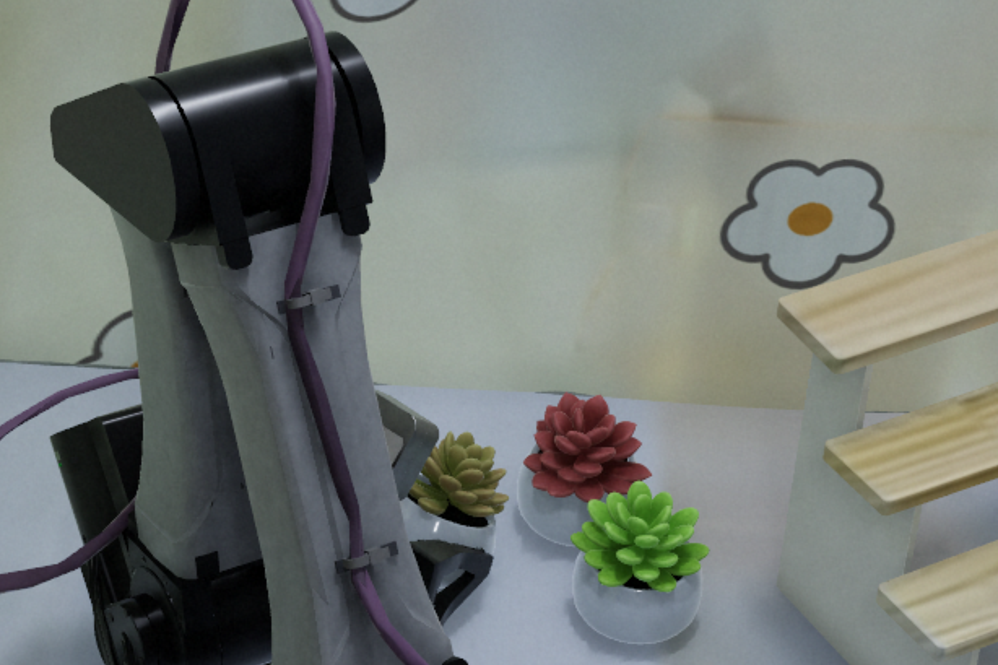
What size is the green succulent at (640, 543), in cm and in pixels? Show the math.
Real size ≈ 7.9 cm
Endpoints: (640, 481), (640, 643)
Size in pixels = 643 - 481 = 162 px
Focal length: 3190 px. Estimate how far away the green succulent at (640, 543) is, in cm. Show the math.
Distance = focal length * real size / size in pixels = 3190 * 7.9 / 162 = 155.6 cm
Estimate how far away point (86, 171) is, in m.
1.272
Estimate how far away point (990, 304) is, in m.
1.512
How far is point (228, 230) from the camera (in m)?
1.203
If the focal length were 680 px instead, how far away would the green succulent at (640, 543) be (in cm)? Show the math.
Distance = focal length * real size / size in pixels = 680 * 7.9 / 162 = 33.2 cm
